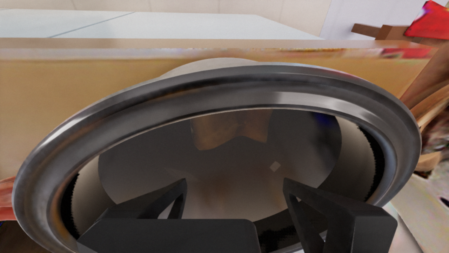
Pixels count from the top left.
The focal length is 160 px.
For the arm to point straight at the surface at column 180, row 28, its up/down shift in the gripper's own frame is 21 centimetres up.
For the arm to point straight at the red wrapper at pixel column 433, row 23, its up/down shift in the gripper's own frame is 16 centimetres up.
For the arm to point straight at the surface at column 5, row 186, its up/down shift in the gripper's own frame is 2 centimetres down.
For the arm to point straight at the surface at column 105, row 37, its up/down shift in the gripper's own frame is 16 centimetres up.
The axial distance from the jaws to the red wrapper at pixel column 433, row 23 is 9 centimetres.
The surface at column 5, row 186 has a depth from the camera of 18 centimetres.
